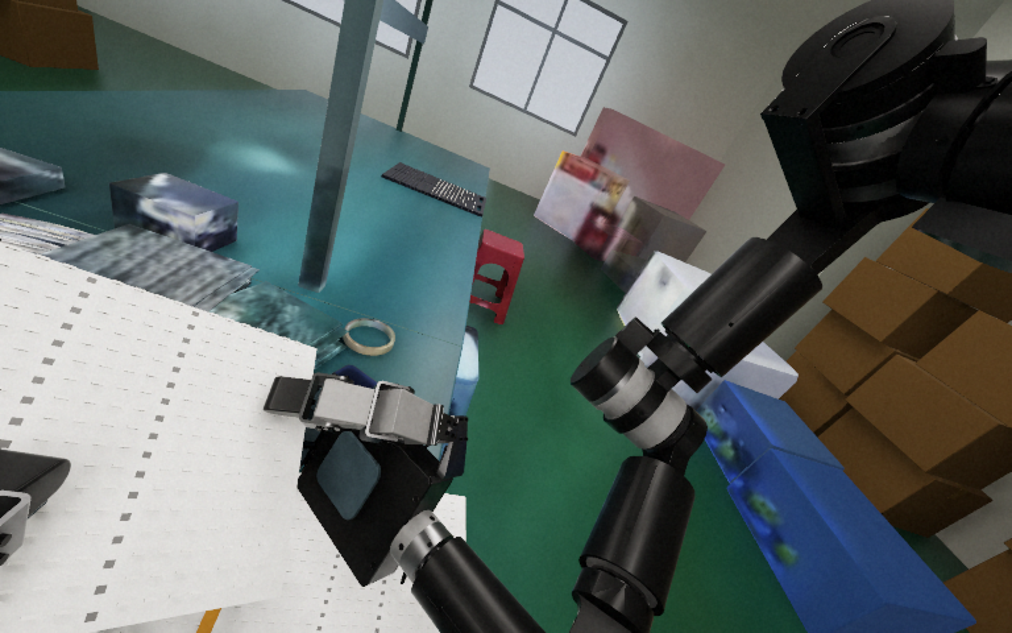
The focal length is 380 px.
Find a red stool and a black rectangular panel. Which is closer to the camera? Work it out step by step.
Red stool: pixel (502, 256), depth ~ 220.7 cm
Black rectangular panel: pixel (465, 202), depth ~ 158.7 cm
Comparison: 158.7 < 220.7
Closer to the camera: black rectangular panel
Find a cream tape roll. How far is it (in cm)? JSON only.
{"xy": [382, 326], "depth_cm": 71.5}
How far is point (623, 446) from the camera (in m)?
1.892
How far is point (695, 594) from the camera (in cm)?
137.3
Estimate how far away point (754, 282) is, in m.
0.358
